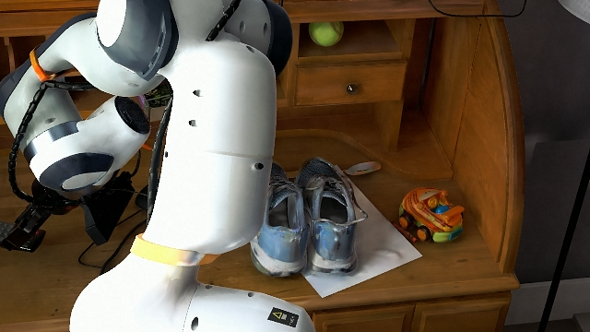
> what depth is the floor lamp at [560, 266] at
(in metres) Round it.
approx. 2.1 meters
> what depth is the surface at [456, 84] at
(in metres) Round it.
approx. 1.8 meters
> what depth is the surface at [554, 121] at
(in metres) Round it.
approx. 2.2 meters
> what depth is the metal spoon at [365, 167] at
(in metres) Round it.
approx. 1.9 meters
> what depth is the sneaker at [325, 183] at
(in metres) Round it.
approx. 1.6 meters
